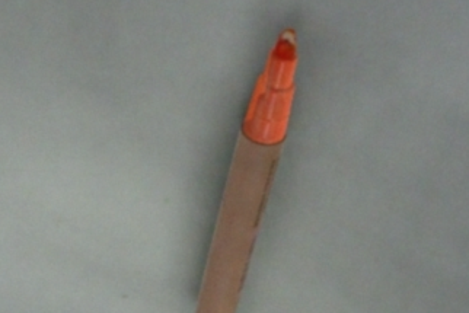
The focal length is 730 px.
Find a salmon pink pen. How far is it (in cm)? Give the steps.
Location: (248, 205)
Endpoints: (227, 179), (270, 190)
Apparent size = √((270 − 227)² + (190 − 179)²) = 44 px
Actual size ≈ 1.1 cm
Distance = focal length × actual size / apparent size = 730 × 1.1 / 44 = 18.3 cm
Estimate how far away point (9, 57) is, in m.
0.171
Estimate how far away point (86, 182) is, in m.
0.198
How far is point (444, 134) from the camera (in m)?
0.173
